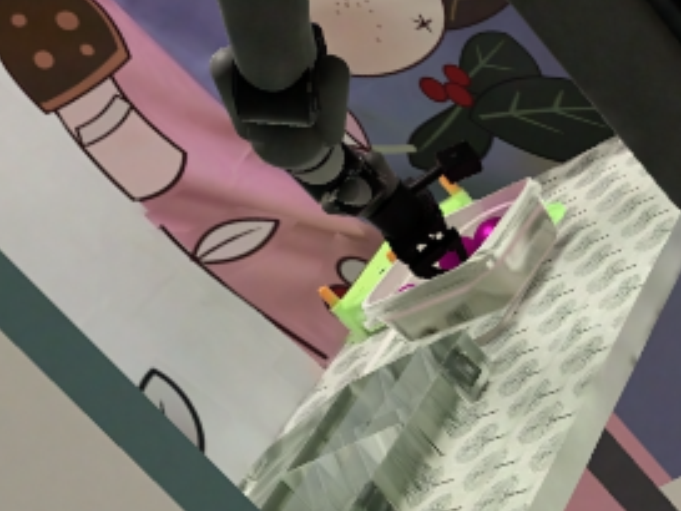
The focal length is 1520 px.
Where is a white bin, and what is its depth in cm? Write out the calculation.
Pixel: (535, 230)
Endpoints: (364, 313), (554, 224)
Size in pixels = √((554 − 364)² + (313 − 224)²) = 210 px
True size ≈ 23.8 cm
Distance = focal length × true size ÷ size in pixels = 1520 × 23.8 ÷ 210 = 172.3 cm
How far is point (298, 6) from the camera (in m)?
1.18
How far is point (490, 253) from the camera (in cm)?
159.0
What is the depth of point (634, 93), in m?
1.18
